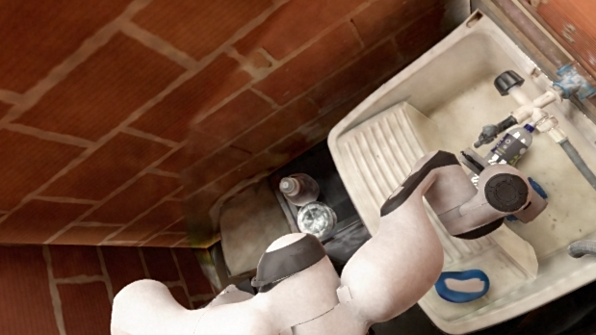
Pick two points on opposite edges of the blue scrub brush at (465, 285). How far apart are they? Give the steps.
Actual size ~ 10.5 cm
Endpoints: (436, 289), (489, 283)
Size in the image = sqrt((489 - 436)**2 + (289 - 283)**2) = 53 px
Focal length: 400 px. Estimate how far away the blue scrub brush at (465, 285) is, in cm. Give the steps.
Distance = focal length * actual size / size in the image = 400 * 10.5 / 53 = 79.2 cm
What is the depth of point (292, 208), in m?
1.365
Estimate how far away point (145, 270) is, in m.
1.564
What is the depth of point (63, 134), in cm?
84.8
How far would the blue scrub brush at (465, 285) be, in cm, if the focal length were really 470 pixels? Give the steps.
Distance = focal length * actual size / size in the image = 470 * 10.5 / 53 = 93.1 cm
